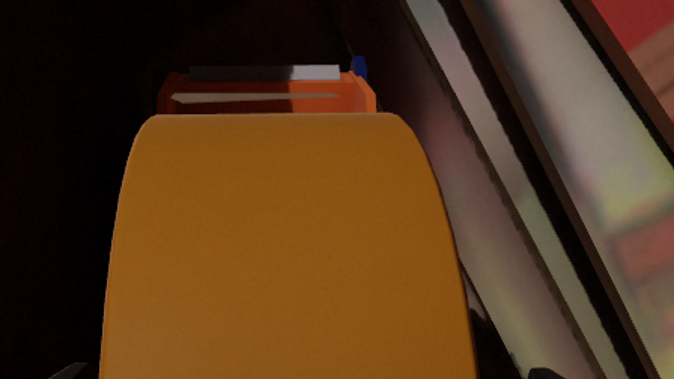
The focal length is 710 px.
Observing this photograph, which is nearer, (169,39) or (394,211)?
(394,211)

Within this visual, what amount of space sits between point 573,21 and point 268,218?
0.124 m

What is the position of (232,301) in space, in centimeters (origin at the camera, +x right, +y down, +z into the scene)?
(-1.5, 1.6, 10.2)

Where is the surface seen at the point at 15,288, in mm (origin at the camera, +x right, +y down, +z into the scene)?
(-60, 18, 129)

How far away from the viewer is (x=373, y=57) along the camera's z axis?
252 millimetres

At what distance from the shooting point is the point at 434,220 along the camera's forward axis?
114 mm

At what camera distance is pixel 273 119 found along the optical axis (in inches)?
5.58

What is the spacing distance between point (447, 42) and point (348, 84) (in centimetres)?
4.3

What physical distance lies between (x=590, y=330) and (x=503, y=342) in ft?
0.099

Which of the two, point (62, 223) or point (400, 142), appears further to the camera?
point (62, 223)

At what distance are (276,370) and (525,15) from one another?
134 millimetres

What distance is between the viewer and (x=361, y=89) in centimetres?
20.4

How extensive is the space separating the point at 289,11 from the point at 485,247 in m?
0.113

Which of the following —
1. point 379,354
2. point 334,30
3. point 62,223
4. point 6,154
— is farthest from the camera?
point 334,30

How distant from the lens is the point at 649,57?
7.22 inches

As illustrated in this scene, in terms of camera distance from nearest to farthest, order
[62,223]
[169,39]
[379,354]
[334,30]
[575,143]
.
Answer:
[379,354] < [62,223] < [575,143] < [334,30] < [169,39]

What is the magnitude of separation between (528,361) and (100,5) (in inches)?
7.48

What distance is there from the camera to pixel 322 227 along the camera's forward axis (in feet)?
0.365

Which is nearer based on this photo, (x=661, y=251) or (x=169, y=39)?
(x=661, y=251)

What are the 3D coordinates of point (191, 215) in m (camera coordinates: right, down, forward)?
(-0.023, 0.004, 0.111)

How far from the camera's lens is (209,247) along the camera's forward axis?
107 millimetres

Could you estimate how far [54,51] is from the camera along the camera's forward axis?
152 mm

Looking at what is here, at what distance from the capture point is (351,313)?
0.104 m
